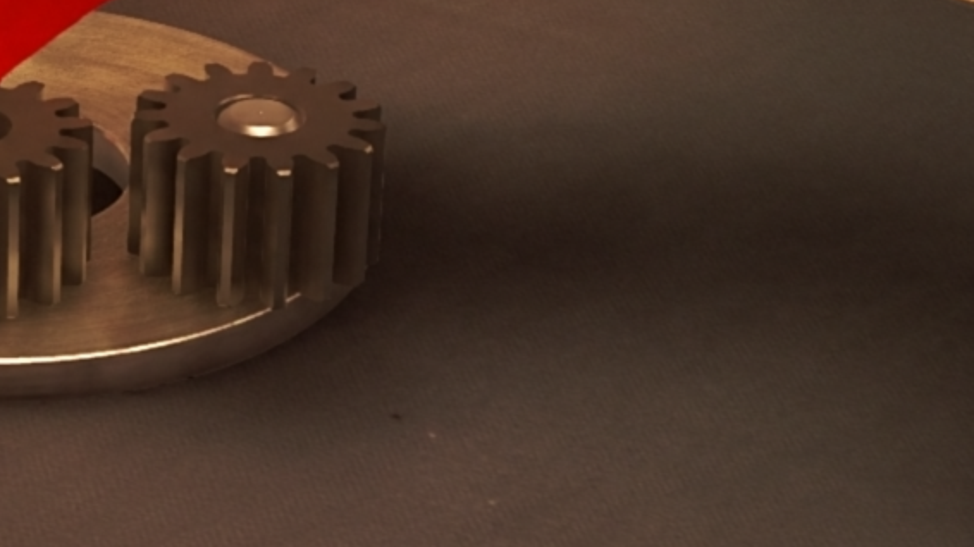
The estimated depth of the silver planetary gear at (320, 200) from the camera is seven hundred twenty-five millimetres.
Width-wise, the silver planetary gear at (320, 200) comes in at forty-two millimetres.
